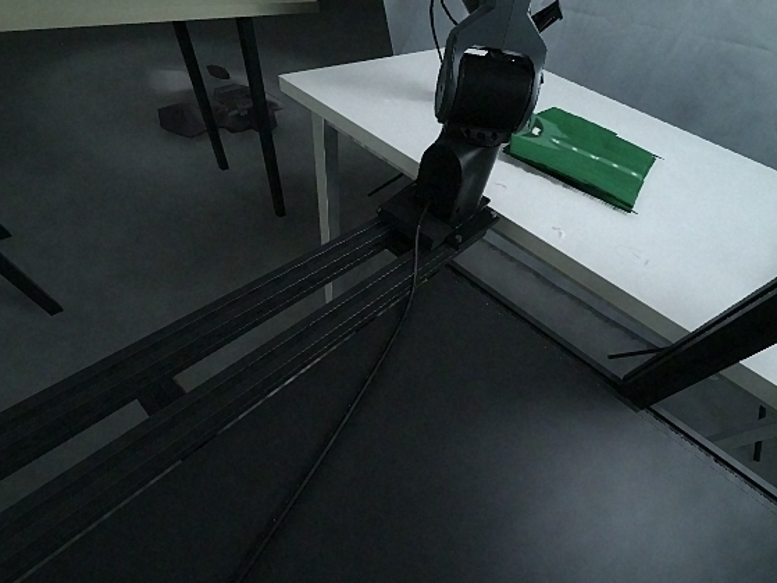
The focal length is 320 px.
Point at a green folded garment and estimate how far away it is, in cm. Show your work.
Location: (551, 149)
Edge pixels: (528, 127), (643, 184)
Apparent span = sqrt((643 - 528)**2 + (184 - 127)**2) = 128 px
True span ~ 23.2 cm
Depth = focal length * true span / apparent span = 320 * 23.2 / 128 = 58.0 cm
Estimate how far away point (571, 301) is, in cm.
148.0
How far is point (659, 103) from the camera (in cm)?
93.6
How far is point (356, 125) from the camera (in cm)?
55.4
